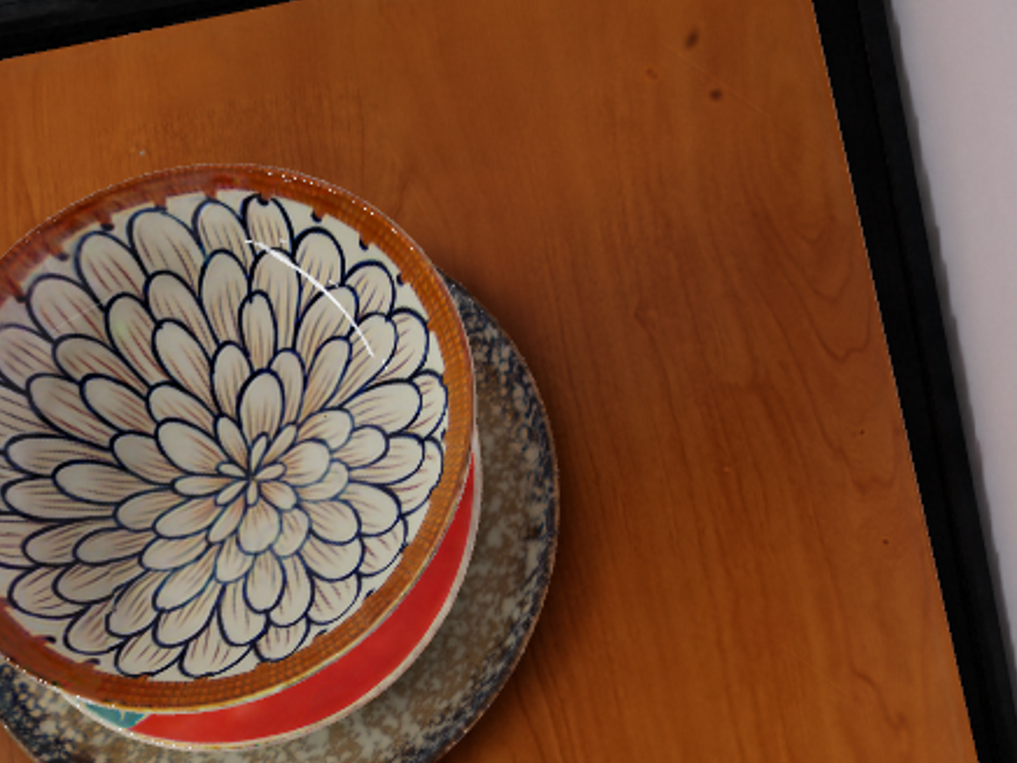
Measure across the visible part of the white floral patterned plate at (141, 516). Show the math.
True size ≈ 20.4 cm
Edge pixels: (194, 165), (194, 714)
Size in pixels = 714 - 165 = 549 px
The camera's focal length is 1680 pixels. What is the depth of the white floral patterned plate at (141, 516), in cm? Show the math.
Distance = focal length · true size / size in pixels = 1680 · 20.4 / 549 = 62.4 cm
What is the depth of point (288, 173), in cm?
61.7
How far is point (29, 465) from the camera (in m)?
0.62
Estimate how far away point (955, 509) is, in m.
0.74
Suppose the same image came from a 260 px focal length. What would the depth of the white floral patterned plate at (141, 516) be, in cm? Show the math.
Distance = focal length · true size / size in pixels = 260 · 20.4 / 549 = 9.7 cm
